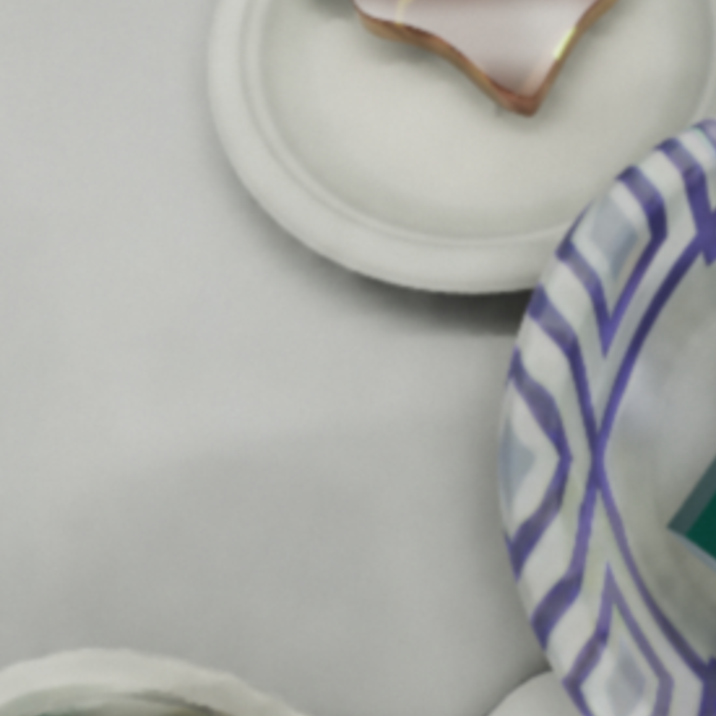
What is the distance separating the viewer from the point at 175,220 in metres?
0.22

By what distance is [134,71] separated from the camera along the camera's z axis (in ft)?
0.79

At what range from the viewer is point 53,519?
0.22 metres

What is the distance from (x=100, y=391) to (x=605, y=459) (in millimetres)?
141

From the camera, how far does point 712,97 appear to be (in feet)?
0.56

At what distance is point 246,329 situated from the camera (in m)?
0.21

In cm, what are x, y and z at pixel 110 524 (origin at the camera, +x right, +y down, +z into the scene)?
(-7.0, 4.7, 21.2)

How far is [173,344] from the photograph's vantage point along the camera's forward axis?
8.52 inches

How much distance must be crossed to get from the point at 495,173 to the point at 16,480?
16.6cm

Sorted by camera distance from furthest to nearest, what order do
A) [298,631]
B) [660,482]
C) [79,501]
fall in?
1. [79,501]
2. [298,631]
3. [660,482]

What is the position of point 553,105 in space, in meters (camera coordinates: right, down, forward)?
(0.052, -0.066, 0.196)

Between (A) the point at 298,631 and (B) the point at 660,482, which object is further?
(A) the point at 298,631

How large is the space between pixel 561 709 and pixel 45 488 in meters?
0.16

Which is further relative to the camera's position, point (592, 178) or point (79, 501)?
point (79, 501)

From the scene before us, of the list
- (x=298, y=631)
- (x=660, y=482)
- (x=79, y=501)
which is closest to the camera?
(x=660, y=482)

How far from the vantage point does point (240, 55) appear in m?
0.21

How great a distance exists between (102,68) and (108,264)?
0.237 feet

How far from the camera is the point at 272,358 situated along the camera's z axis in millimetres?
207

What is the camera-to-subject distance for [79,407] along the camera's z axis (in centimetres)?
22.2

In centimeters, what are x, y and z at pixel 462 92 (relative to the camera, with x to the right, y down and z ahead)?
(2.9, -7.1, 20.3)

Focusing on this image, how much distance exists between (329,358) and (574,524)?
0.08 m

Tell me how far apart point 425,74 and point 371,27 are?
2.0 centimetres
